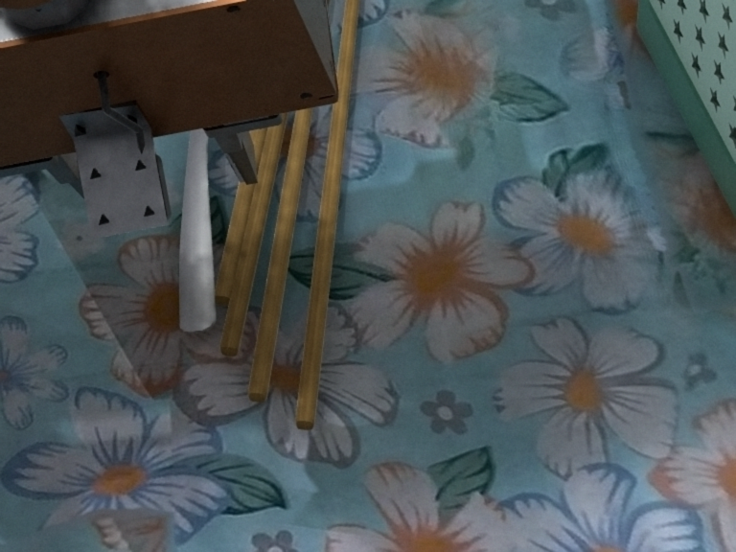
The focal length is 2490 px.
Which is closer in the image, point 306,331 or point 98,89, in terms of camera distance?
point 98,89

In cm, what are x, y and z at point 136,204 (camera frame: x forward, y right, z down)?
(85.3, -7.9, -2.4)

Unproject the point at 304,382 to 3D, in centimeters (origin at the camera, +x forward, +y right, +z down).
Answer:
(93.5, -2.4, 4.0)

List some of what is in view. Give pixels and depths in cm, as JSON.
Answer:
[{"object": "steel spoon", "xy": [201, 288], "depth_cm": 96.1}, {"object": "chopstick", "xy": [270, 295], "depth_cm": 95.9}]

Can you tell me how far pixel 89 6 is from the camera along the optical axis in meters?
0.793

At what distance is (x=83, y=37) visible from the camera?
79.3 centimetres

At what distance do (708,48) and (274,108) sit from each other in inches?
7.92

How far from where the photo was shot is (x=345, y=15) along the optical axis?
3.438 feet

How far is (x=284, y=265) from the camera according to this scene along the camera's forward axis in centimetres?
96.8

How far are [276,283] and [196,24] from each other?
189mm

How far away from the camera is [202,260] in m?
0.967

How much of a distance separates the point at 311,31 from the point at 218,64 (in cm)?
3.3

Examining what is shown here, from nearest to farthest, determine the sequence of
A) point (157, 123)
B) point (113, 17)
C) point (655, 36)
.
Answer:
point (113, 17)
point (157, 123)
point (655, 36)

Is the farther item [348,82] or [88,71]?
[348,82]

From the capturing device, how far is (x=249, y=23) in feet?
2.615

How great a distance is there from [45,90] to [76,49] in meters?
0.029

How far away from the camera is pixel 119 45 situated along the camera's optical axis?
80.0 centimetres

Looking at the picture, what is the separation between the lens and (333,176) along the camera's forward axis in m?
0.994
